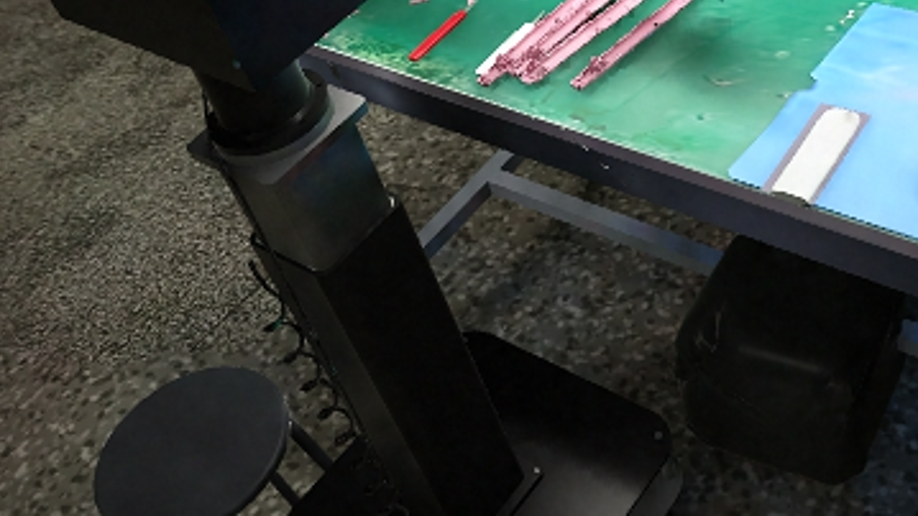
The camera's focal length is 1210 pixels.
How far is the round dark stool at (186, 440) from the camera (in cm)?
184.7
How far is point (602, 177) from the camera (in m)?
1.600
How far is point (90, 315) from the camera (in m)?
2.845
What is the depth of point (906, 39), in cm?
154.5
